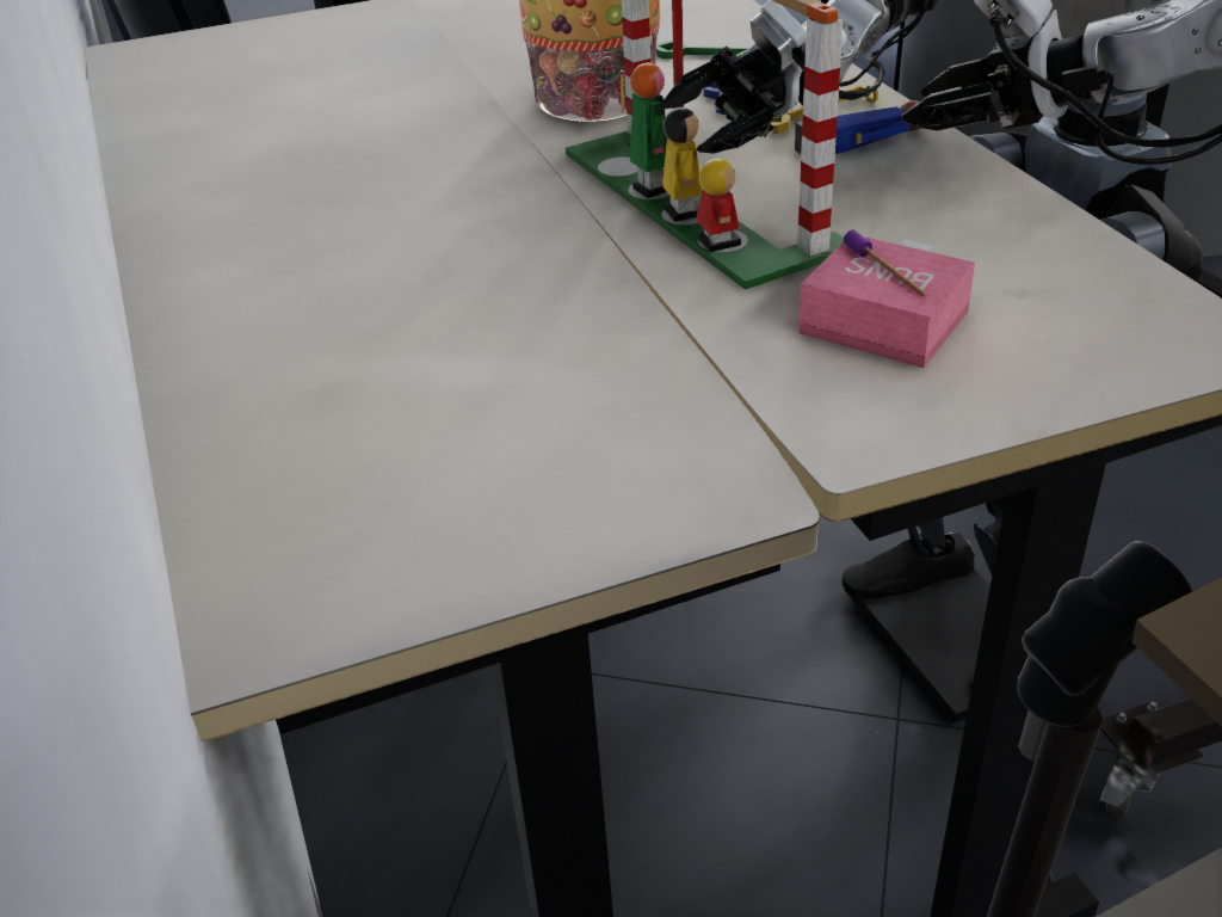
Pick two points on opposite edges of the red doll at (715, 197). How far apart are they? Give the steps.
Real size: about 8.0 cm
Edges: (713, 159), (720, 250)
Size in pixels = sqrt((720 - 713)^2 + (250 - 159)^2) = 91 px
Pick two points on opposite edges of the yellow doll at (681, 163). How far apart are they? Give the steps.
Real size: about 10.2 cm
Edges: (679, 107), (683, 220)
Size in pixels = sqrt((683 - 679)^2 + (220 - 107)^2) = 113 px
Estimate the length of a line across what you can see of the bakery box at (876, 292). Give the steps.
Real size: about 12.7 cm
Edges: (810, 274), (964, 317)
Size in pixels = sqrt((964 - 810)^2 + (317 - 274)^2) = 160 px
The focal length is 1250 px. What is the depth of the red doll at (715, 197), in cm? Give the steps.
Depth = focal length * real size / size in pixels = 1250 * 8.0 / 91 = 109.9 cm
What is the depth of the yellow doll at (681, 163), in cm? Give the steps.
Depth = focal length * real size / size in pixels = 1250 * 10.2 / 113 = 112.8 cm
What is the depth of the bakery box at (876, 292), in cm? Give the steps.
Depth = focal length * real size / size in pixels = 1250 * 12.7 / 160 = 99.2 cm
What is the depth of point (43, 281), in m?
0.598
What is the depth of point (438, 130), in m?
1.346
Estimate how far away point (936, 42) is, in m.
2.693
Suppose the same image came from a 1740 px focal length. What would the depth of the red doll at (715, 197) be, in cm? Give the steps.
Depth = focal length * real size / size in pixels = 1740 * 8.0 / 91 = 153.0 cm
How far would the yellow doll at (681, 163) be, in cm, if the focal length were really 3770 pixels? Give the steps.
Depth = focal length * real size / size in pixels = 3770 * 10.2 / 113 = 340.3 cm
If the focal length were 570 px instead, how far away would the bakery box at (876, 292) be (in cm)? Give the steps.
Depth = focal length * real size / size in pixels = 570 * 12.7 / 160 = 45.2 cm
